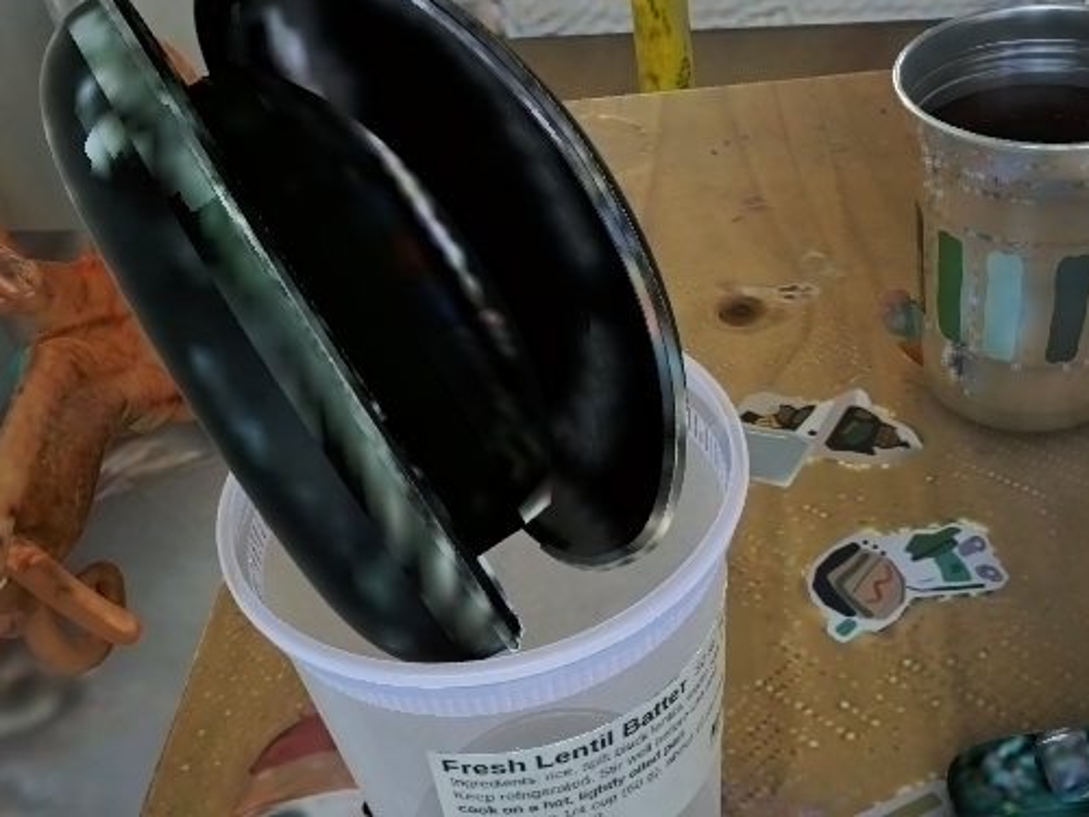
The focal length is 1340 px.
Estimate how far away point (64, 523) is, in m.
1.168
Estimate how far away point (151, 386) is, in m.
1.282
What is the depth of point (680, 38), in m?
1.493
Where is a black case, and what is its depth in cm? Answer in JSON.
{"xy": [451, 260], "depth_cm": 31.6}
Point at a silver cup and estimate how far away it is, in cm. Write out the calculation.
Position in the image: (1033, 234)
Opposite edges: (948, 407), (1079, 4)
Size in the image = sqrt((1079 - 948)^2 + (407 - 4)^2) = 424 px
Physical size: about 14.4 cm
Depth = focal length * physical size / size in the image = 1340 * 14.4 / 424 = 45.5 cm
